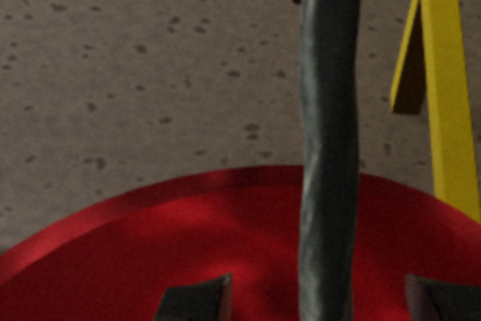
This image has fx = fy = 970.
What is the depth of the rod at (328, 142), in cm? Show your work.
Actual span ≈ 1.3 cm
Endpoints: (303, 142), (358, 143)
Span in the image = √((358 − 303)² + (143 − 142)²) = 55 px
Distance = focal length × actual span ÷ span in the image = 970 × 1.3 ÷ 55 = 22.9 cm
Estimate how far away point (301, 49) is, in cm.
22.4
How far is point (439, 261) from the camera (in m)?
0.44
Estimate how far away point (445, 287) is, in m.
0.20
